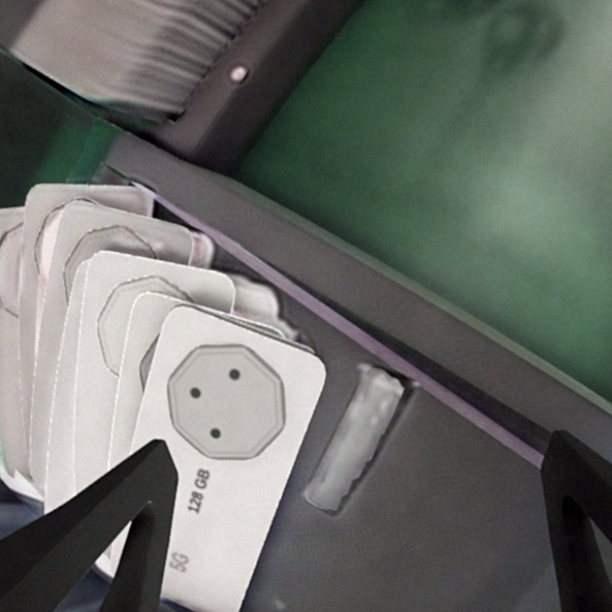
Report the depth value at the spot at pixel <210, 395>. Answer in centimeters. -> Around 20.6 centimeters.
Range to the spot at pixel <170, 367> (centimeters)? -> Around 20.7 centimeters.
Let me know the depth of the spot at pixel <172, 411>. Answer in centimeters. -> Around 20.8 centimeters.
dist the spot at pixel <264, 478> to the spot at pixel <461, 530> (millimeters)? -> Around 94 millimeters.
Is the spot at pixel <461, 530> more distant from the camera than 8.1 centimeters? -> Yes.
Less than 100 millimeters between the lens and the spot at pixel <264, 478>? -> No.
